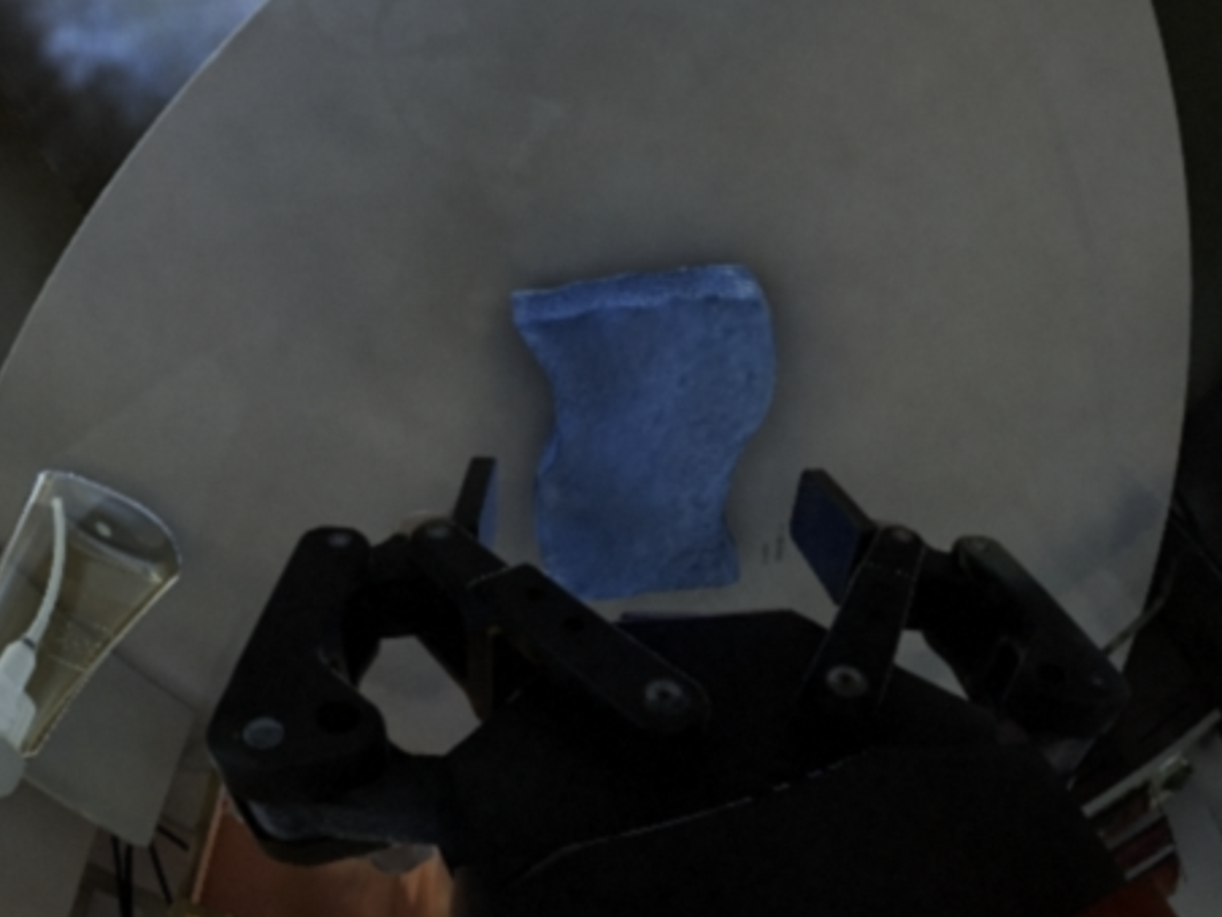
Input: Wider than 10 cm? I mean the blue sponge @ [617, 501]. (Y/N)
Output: N.
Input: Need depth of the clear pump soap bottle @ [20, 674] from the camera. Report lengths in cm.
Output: 12.1 cm or so.
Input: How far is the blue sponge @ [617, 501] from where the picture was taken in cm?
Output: Approximately 17.9 cm.
